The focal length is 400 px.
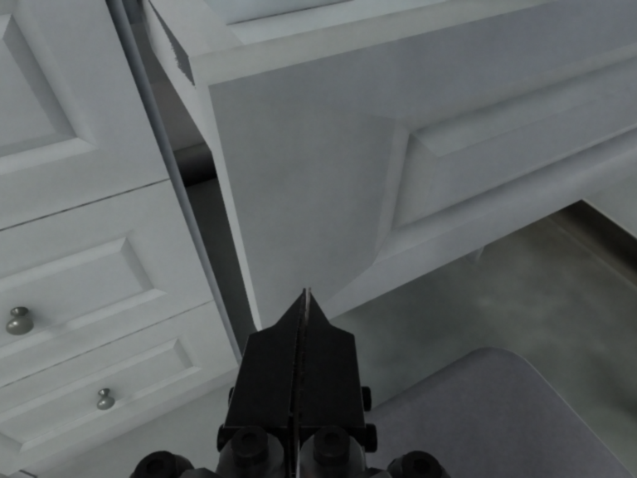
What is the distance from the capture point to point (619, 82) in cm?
18.6

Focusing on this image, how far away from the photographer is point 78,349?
513mm

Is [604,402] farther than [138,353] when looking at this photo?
Yes

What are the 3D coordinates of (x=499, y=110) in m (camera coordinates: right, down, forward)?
(0.073, -0.051, 0.161)

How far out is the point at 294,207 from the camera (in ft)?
0.445

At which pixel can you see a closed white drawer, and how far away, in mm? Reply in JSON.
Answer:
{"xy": [34, 429], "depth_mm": 581}

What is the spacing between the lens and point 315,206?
5.53 inches

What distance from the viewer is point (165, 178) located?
40.5 centimetres

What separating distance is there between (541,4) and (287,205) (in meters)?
0.102

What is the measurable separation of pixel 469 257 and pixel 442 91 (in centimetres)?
92.0

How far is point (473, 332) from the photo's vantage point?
0.865m

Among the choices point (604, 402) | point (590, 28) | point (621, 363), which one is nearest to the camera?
point (590, 28)

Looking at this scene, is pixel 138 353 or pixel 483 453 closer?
pixel 483 453

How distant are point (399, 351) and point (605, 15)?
0.764 m

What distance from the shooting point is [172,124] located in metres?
1.080

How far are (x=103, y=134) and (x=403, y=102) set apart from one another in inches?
12.16

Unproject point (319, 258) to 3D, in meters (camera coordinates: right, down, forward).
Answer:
(0.001, 0.008, 0.164)

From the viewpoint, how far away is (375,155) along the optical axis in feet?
0.450
